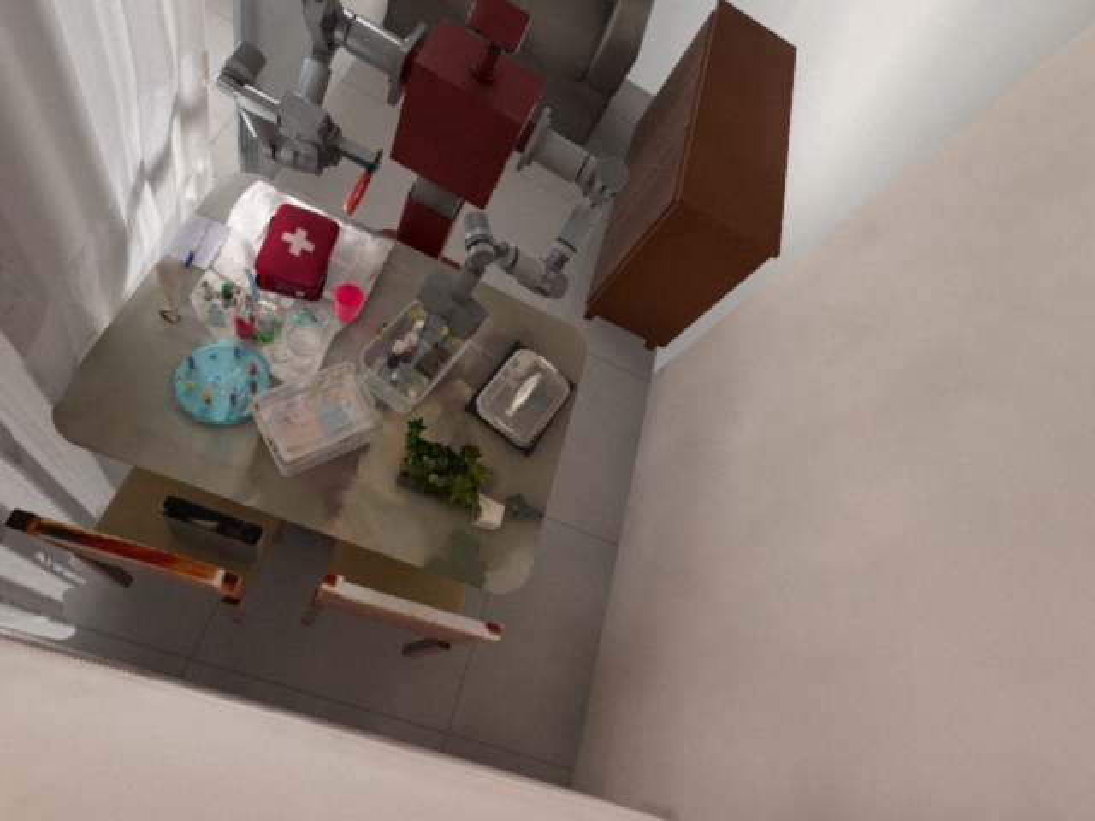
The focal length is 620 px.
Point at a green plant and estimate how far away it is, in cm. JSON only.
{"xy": [454, 479], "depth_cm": 142.5}
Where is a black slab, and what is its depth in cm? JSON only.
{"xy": [479, 418], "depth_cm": 158.1}
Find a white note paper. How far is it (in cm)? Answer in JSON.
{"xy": [192, 224], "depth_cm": 149.4}
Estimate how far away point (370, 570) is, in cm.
162.9
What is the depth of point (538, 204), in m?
3.024
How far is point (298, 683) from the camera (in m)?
1.879
